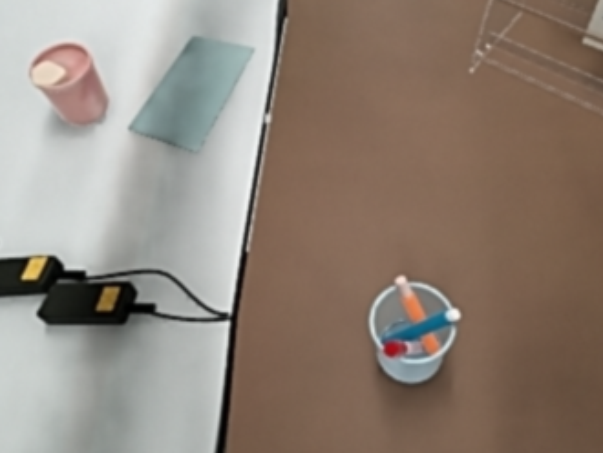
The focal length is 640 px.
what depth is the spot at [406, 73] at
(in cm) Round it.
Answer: approximately 101 centimeters
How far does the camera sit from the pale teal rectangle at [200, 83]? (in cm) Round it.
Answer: approximately 105 centimeters
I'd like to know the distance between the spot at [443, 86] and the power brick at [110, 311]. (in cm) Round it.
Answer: approximately 59 centimeters
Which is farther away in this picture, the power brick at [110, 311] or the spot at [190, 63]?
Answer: the spot at [190, 63]
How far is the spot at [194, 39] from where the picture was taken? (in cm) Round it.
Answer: approximately 110 centimeters
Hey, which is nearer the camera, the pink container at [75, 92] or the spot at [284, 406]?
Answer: the spot at [284, 406]
